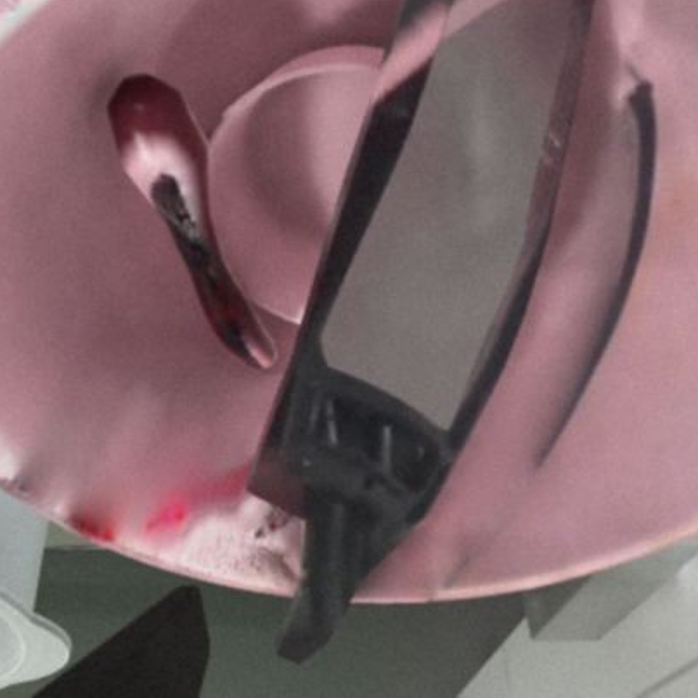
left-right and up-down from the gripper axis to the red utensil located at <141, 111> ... Left by 9.6 centimetres, then up by 6.9 centimetres
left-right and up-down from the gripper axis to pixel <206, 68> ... Left by 9.8 centimetres, then up by 8.1 centimetres
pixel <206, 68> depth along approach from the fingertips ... 18.4 centimetres
